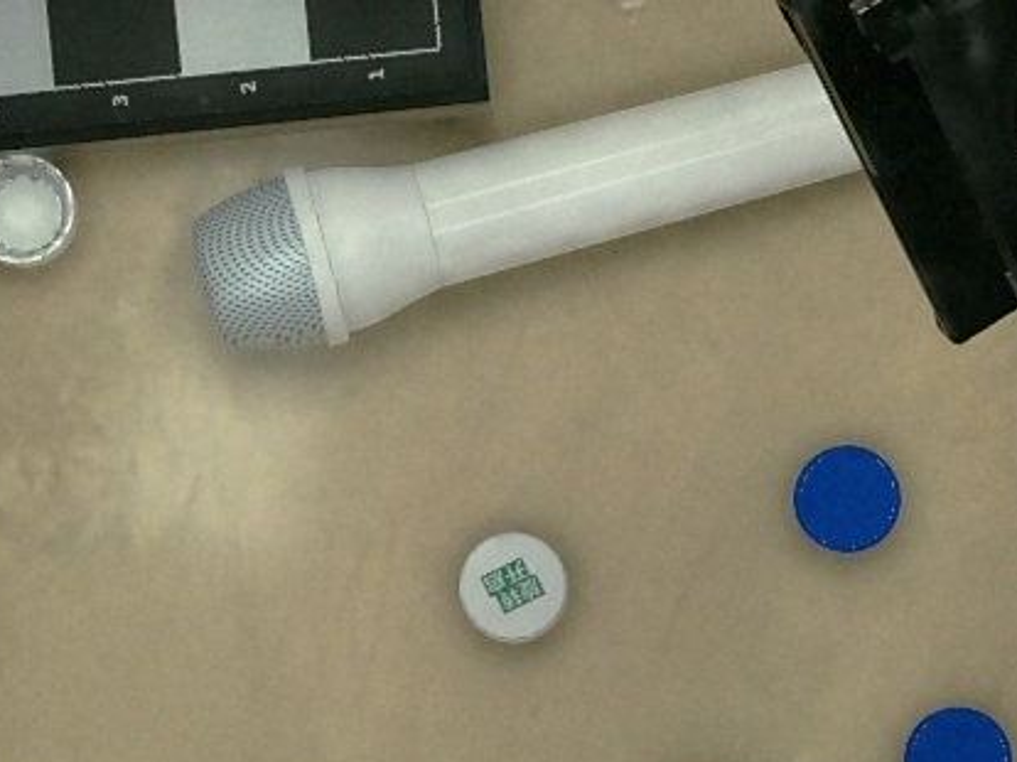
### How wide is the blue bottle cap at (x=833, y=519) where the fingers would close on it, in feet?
Approximately 0.1 feet

